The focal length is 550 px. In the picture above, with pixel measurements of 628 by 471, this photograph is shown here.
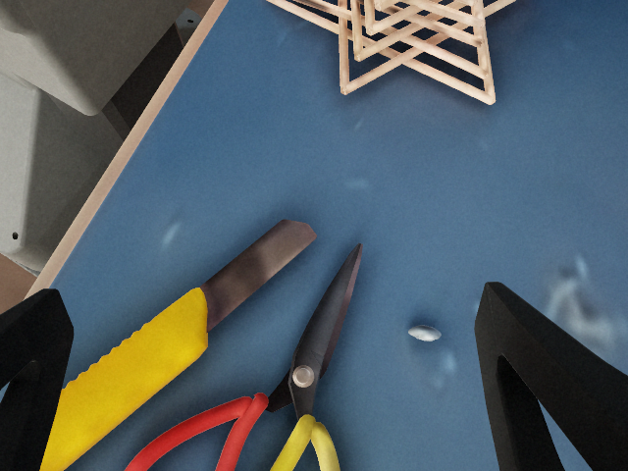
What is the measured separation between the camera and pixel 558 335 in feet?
0.288

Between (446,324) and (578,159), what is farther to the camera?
(578,159)

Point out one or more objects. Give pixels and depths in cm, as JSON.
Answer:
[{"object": "scissors", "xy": [315, 340], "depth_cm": 23.6}, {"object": "yellow utility knife", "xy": [152, 356], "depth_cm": 22.5}]

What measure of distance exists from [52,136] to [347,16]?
1.955ft

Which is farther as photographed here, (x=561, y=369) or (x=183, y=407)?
(x=183, y=407)

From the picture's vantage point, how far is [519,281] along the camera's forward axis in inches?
9.90

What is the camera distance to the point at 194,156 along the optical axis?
0.272 meters

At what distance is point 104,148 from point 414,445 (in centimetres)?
58.3

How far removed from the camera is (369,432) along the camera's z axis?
232 mm

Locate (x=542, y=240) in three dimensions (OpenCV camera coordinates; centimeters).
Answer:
(10.8, 0.3, 25.7)

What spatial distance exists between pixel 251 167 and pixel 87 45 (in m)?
0.248

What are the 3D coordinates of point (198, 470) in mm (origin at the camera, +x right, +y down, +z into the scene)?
(-48, 98, 228)

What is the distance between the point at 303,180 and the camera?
0.268 m

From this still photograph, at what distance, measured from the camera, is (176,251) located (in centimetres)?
25.7

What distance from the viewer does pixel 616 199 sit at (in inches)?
10.37

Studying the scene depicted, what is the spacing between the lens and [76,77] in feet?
1.436

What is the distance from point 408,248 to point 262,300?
7.2 centimetres

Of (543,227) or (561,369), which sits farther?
(543,227)
